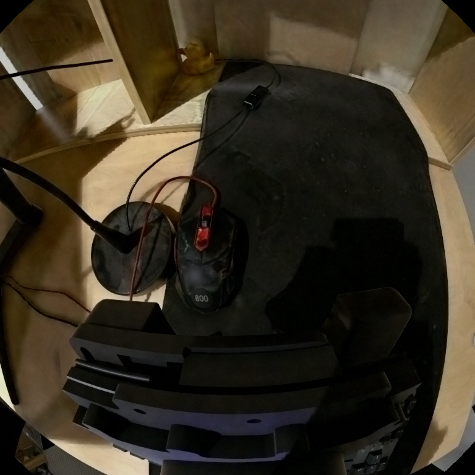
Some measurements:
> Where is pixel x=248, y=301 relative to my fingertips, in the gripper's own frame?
0.1 inches right, 1.1 inches down, 2.8 inches forward
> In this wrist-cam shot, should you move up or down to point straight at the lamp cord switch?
up
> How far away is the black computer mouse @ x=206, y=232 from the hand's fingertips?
4.3 inches
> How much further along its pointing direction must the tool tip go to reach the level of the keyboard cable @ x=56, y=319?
1.7 inches
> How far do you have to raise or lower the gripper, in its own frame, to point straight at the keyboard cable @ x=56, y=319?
2.7 inches down
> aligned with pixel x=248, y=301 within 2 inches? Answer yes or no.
yes
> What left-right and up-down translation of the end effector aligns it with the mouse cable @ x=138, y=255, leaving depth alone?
4.4 inches left, 1.0 inches up
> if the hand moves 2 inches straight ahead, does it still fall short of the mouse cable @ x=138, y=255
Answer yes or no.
yes
